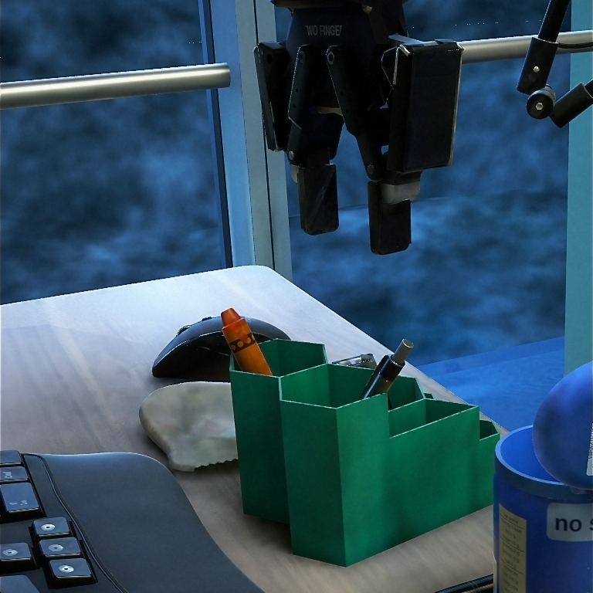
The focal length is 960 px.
In camera coordinates, the ballpoint pen at pixel (376,383) has a depth of four hundred sixty-three millimetres.
The range from the camera to the point at (353,96) is four hundred sixty millimetres.
The distance between the lens and the green hexagonal pen holder at pixel (428,456) is four hundred eighty-nine millimetres.
When the point at (90,429) and the point at (91,565) are compared by distance to the camera, the closer is the point at (91,565).
Seen from the camera, the point at (444,148) lies at a depth of four hundred fifty-one millimetres.
